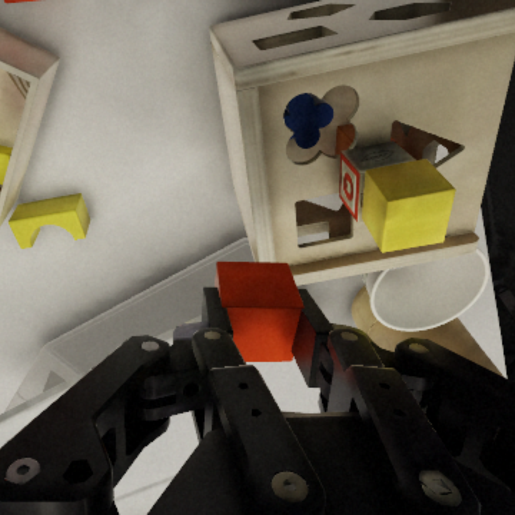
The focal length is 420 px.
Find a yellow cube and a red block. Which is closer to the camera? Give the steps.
Yellow cube: at (394, 192), depth ≈ 18.7 cm
Red block: at (269, 334), depth ≈ 15.6 cm
Compare the depths: 15.6 < 18.7
Closer: red block
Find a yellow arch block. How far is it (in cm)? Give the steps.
Pixel: (23, 219)
Edges: (11, 227), (88, 214)
Size in the image = √((88 - 11)² + (227 - 214)²) = 78 px
True size ≈ 6.6 cm
Depth = focal length · true size / size in the image = 420 · 6.6 / 78 = 35.5 cm
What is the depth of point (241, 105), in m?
0.202
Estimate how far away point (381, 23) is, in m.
0.209
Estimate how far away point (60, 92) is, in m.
0.328
